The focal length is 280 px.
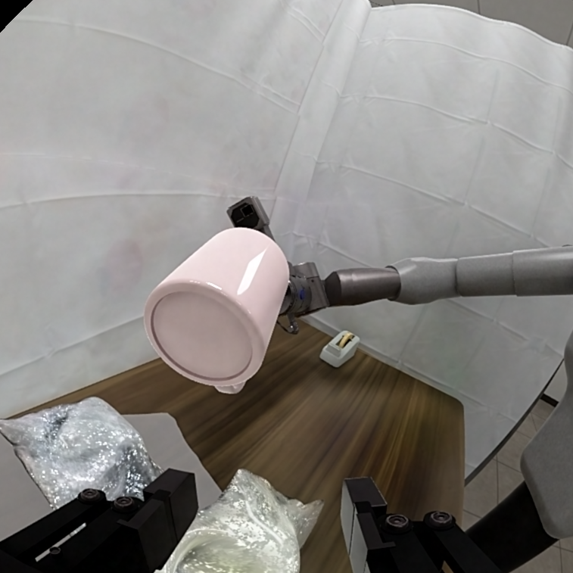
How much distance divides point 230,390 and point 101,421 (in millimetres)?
139

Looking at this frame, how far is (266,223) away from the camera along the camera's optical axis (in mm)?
382

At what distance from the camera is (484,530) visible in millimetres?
234

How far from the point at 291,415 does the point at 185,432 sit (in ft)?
0.607

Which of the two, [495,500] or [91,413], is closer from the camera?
[91,413]

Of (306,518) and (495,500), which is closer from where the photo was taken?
(306,518)

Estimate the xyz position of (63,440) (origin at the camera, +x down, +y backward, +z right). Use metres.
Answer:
(0.135, -0.173, -0.208)

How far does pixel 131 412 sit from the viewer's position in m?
0.344

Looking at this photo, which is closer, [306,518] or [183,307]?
[183,307]

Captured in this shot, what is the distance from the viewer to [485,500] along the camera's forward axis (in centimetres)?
95.5

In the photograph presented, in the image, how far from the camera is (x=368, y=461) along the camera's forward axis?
375 millimetres

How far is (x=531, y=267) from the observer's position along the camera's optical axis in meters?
0.359

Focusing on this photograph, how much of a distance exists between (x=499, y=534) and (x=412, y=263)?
19.62 inches

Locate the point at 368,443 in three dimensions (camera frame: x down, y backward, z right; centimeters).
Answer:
(26.9, -41.6, 13.9)

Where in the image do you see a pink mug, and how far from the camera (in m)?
(233,301), 0.141 m

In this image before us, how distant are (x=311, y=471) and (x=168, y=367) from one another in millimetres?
306

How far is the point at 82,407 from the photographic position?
0.686ft

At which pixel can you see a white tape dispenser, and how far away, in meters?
(334,350), 0.627 meters

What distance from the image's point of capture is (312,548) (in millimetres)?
221
